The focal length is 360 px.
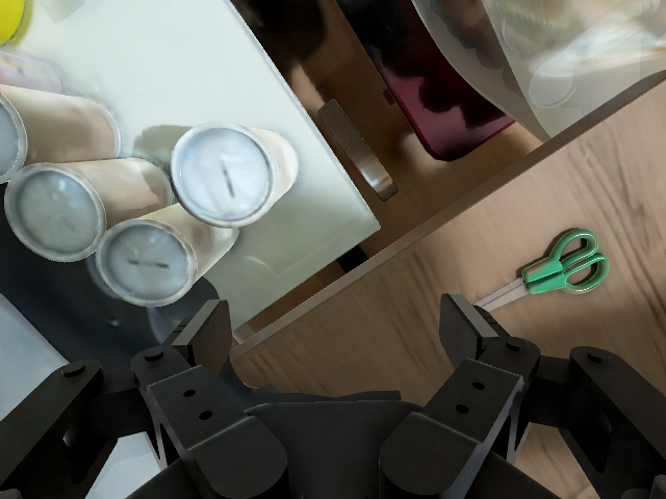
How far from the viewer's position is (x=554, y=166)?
268 mm

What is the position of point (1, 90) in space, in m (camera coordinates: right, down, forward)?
(-0.209, -0.100, 0.228)

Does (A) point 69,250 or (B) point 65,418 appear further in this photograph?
(A) point 69,250

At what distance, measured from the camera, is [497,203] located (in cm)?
27.6

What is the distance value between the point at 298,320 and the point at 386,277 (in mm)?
84

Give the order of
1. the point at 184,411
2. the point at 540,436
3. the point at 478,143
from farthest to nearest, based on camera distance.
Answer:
the point at 478,143 → the point at 540,436 → the point at 184,411

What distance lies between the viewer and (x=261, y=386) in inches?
12.93

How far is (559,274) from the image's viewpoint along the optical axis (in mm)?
283

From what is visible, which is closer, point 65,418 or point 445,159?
point 65,418

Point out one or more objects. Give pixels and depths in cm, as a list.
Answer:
- green scissors [539,276]: 28.3 cm
- beige cylinder [137,255]: 25.2 cm

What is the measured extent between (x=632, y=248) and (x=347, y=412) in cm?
31.2

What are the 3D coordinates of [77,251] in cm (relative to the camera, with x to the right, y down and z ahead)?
(-18.0, 0.1, 25.5)

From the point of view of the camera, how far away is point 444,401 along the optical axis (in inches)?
2.85

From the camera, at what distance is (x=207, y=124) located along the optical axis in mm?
218

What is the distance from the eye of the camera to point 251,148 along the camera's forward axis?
22.6 cm

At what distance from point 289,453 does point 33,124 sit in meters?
0.281

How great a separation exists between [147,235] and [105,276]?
0.042 meters

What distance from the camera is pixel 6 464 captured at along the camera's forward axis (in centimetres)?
6.7
